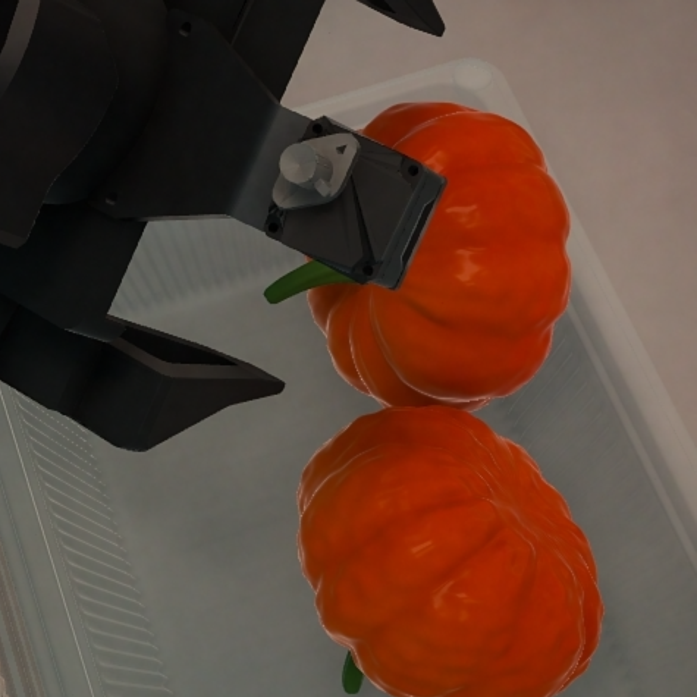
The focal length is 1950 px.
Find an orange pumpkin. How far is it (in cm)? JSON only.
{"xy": [464, 526], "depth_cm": 47.3}
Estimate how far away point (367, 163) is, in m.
0.37
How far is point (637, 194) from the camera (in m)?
0.62
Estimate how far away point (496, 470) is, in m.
0.50
